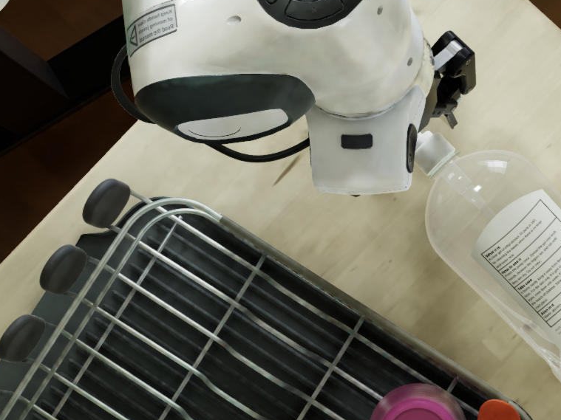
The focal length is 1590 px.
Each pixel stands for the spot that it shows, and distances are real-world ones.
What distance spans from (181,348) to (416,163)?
0.24m

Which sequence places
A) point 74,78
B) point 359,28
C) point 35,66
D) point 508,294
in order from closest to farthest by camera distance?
point 359,28, point 508,294, point 35,66, point 74,78

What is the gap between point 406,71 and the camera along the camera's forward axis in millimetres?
1004

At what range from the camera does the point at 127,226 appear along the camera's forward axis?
3.859ft

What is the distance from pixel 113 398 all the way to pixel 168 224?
14.5 centimetres

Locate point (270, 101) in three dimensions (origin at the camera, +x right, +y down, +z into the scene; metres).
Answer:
(-0.006, -0.065, 0.956)

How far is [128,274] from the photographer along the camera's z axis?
4.178 feet

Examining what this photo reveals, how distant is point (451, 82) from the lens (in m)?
1.19

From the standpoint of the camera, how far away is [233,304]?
1.23 m

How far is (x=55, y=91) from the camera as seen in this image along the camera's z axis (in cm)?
203.2

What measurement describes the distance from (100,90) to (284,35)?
1240mm

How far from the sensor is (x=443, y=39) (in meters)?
1.15

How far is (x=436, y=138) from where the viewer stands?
123.9 centimetres

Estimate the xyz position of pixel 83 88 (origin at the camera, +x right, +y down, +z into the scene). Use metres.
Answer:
(-0.262, -0.162, 2.124)

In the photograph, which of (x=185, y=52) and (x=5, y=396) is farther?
(x=5, y=396)

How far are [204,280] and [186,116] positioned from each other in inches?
12.64

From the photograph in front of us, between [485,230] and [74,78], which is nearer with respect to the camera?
[485,230]
